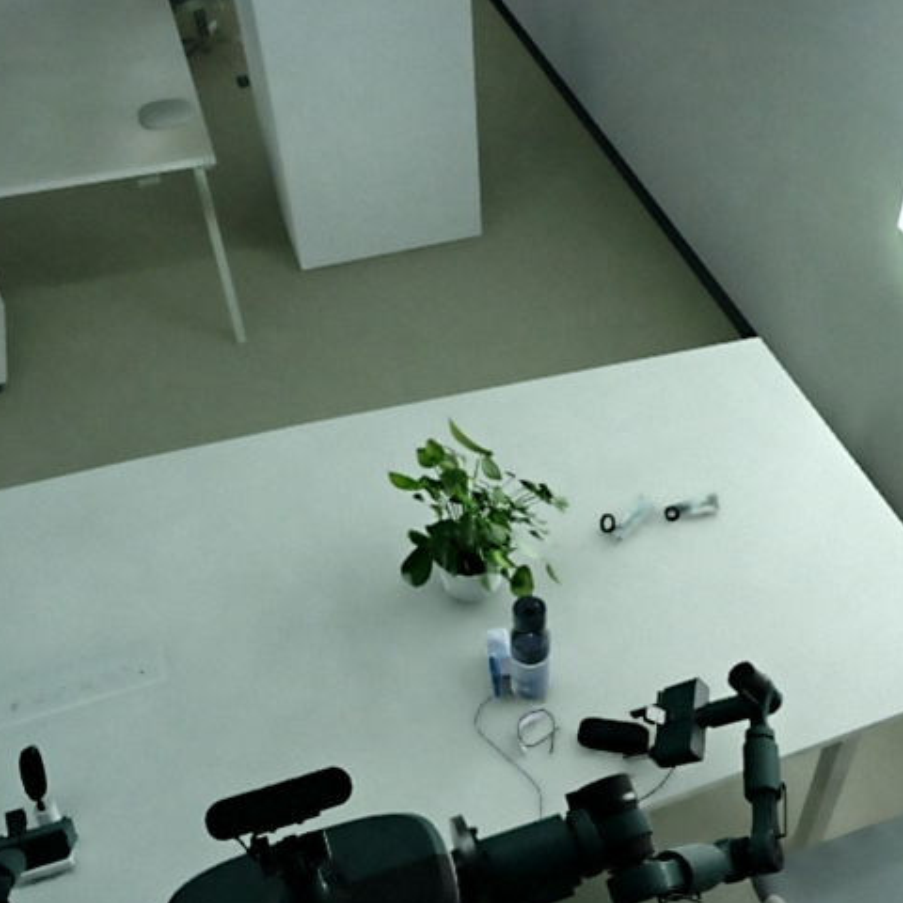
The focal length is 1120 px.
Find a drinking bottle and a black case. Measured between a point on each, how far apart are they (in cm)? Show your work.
Drinking bottle: pixel (533, 657), depth ≈ 201.5 cm
Black case: pixel (610, 734), depth ≈ 202.9 cm
Difference in the image plane ≈ 19.9 cm
Depth difference = 202.9 - 201.5 = 1.4 cm
Distance = √(difference in the image plane² + depth difference²) = √(19.9² + 1.4²) = 19.9 cm
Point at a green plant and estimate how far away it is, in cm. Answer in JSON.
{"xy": [465, 561], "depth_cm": 211.9}
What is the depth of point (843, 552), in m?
2.39
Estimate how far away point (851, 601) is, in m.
2.29
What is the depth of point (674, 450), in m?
2.60
